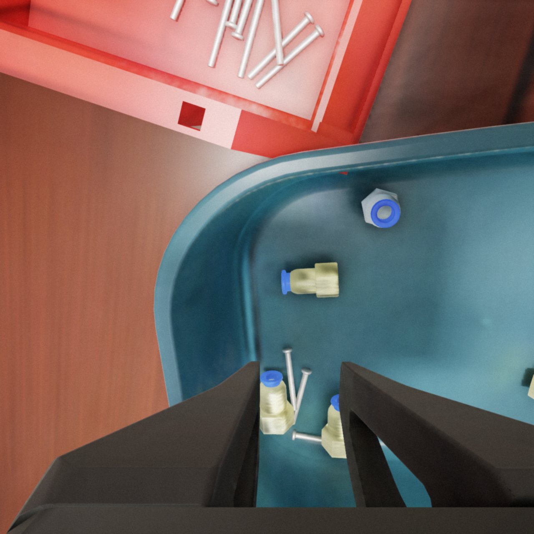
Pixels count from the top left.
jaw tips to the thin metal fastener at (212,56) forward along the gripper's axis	3.0 in
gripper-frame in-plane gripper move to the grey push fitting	1.3 in right and 1.7 in up
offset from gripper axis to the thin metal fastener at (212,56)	1.2 in left and 3.8 in up
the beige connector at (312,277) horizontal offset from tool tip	0.4 in right
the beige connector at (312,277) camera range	7.1 in
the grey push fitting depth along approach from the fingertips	2.0 in
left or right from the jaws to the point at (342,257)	right
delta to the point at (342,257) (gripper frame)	0.9 in right, 0.6 in up and 2.9 in forward
